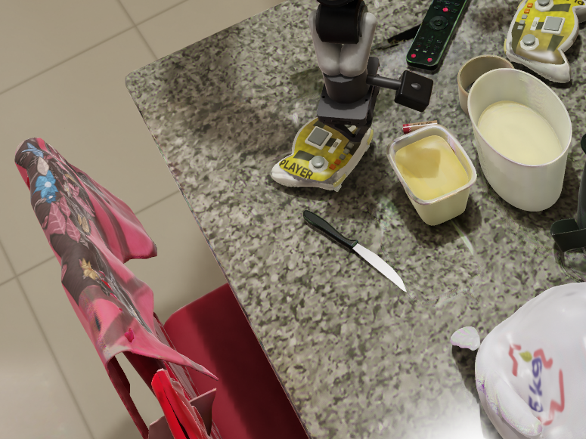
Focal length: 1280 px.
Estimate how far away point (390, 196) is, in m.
1.778
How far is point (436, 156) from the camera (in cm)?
173.3
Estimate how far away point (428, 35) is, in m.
1.909
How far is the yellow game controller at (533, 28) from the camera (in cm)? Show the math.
Actual size ≈ 9.8 cm
Edge pixels: (511, 21), (573, 42)
Apparent size = √((573 − 511)² + (42 − 21)²) = 65 px
Depth = focal length × actual size / apparent size = 1280 × 9.8 / 65 = 193.0 cm
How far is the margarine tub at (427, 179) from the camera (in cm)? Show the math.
Actual size ≈ 13.0 cm
Edge pixels: (413, 131), (459, 215)
Apparent size = √((459 − 413)² + (215 − 131)²) = 96 px
Depth = focal length × actual size / apparent size = 1280 × 13.0 / 96 = 173.3 cm
